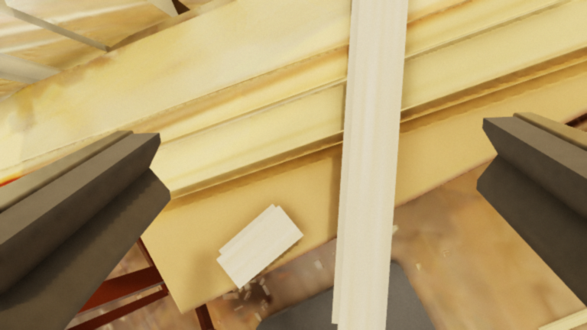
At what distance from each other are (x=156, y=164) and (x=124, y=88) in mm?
42

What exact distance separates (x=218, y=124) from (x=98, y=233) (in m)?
0.132

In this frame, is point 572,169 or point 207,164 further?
point 207,164

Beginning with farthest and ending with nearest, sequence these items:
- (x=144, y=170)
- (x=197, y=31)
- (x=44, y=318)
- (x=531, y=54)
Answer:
(x=197, y=31) → (x=531, y=54) → (x=144, y=170) → (x=44, y=318)

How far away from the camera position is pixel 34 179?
7.4cm

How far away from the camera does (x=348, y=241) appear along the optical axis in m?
0.181

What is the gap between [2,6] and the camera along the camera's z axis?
0.543ft

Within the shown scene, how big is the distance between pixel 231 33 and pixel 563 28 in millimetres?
149

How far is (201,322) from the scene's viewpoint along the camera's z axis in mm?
766

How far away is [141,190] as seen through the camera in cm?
10.1

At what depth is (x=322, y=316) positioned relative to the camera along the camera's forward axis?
1019 mm

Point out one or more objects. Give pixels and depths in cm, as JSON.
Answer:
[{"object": "light wood strip", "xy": [368, 124], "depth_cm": 17.8}, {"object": "small light wood offcut", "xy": [276, 233], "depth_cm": 22.0}]

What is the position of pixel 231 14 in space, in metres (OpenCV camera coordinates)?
(-0.030, -0.073, 0.197)

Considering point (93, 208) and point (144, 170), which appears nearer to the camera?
point (93, 208)

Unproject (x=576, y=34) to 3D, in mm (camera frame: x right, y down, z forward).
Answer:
(122, -56, 175)

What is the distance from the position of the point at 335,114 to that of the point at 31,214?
15.1cm

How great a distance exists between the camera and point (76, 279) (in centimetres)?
7.1

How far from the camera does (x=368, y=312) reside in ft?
0.592
